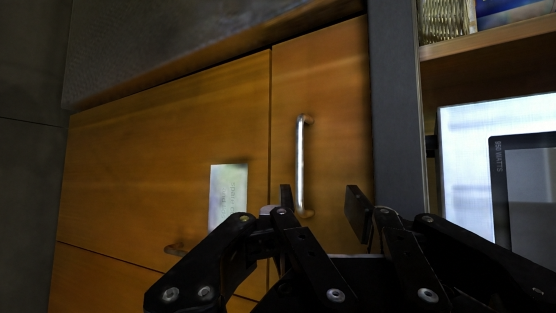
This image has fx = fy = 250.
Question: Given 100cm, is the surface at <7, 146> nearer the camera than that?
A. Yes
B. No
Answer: A. Yes

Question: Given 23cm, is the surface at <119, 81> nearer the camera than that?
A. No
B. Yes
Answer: A. No

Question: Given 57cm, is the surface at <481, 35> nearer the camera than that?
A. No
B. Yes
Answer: B. Yes

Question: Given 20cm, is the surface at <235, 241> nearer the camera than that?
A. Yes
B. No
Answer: A. Yes

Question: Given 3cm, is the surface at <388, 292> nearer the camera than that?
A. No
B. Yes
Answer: A. No

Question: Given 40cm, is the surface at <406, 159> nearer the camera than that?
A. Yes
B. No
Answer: A. Yes

